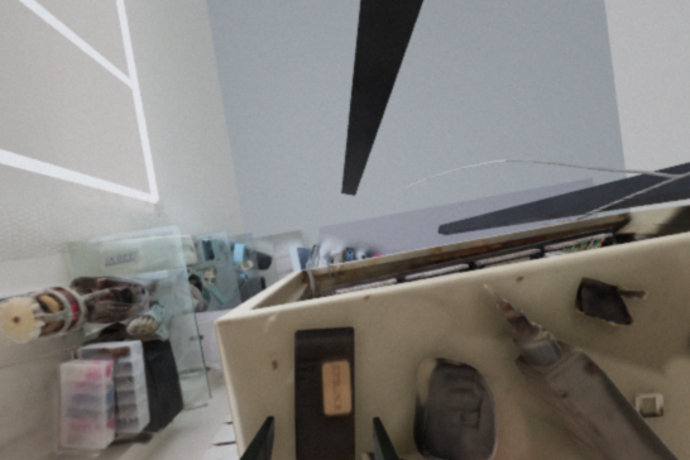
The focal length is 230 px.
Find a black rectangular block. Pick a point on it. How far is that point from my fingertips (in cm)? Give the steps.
Where the fingertips would meet: pixel (324, 441), depth ≈ 11.8 cm
Black rectangular block: pixel (320, 422), depth ≈ 12.8 cm
Forward = object depth - fingertip depth = 12.8 - 11.8 = 1.0 cm
Right of the fingertips ≈ -0.3 cm
Down from the fingertips ≈ -0.4 cm
Distance = √(forward² + right² + down²) = √(1.0² + (-0.3)² + (-0.4)²) = 1.1 cm
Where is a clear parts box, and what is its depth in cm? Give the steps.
Pixel: (91, 382)
Opposite edges: (100, 342), (105, 448)
Apparent size = √((105 - 100)² + (448 - 342)²) = 106 px
Physical size ≈ 25.0 cm
Depth = focal length · physical size / apparent size = 230 · 25.0 / 106 = 54.2 cm
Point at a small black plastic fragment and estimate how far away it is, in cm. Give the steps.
Pixel: (604, 295)
Opposite edges: (605, 322), (614, 285)
Apparent size = √((614 - 605)² + (322 - 285)²) = 38 px
Physical size ≈ 2.1 cm
Depth = focal length · physical size / apparent size = 230 · 2.1 / 38 = 12.7 cm
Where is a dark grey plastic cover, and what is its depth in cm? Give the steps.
Pixel: (461, 425)
Opposite edges: (414, 412), (496, 412)
Apparent size = 496 - 414 = 82 px
Physical size ≈ 4.2 cm
Depth = focal length · physical size / apparent size = 230 · 4.2 / 82 = 11.8 cm
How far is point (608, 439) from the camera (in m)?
0.108
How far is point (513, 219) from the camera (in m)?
0.828
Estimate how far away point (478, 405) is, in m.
0.122
